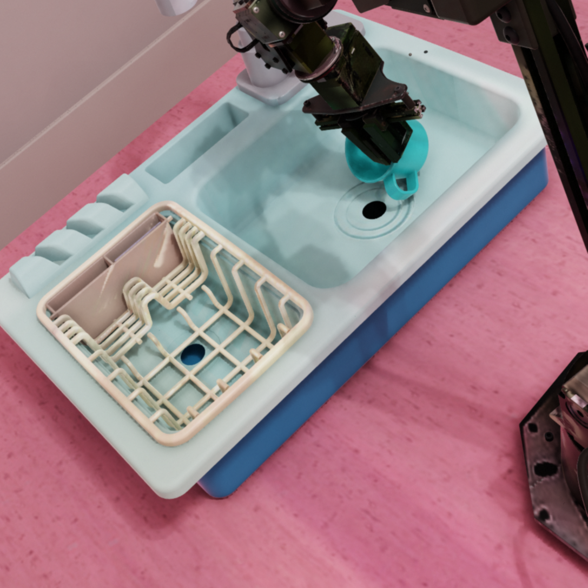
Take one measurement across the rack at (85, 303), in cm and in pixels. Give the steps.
Actual size ≈ 14.3 cm
Edges: (100, 385), (241, 250)
Size in pixels = √((241 - 100)² + (385 - 250)²) = 195 px
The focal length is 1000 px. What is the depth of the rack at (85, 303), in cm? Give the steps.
Distance = focal length × actual size / size in pixels = 1000 × 14.3 / 195 = 73.3 cm
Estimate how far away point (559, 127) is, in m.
0.443
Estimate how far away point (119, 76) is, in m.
2.146
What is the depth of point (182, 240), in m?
0.787
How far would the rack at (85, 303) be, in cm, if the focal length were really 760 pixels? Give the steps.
Distance = focal length × actual size / size in pixels = 760 × 14.3 / 195 = 55.7 cm
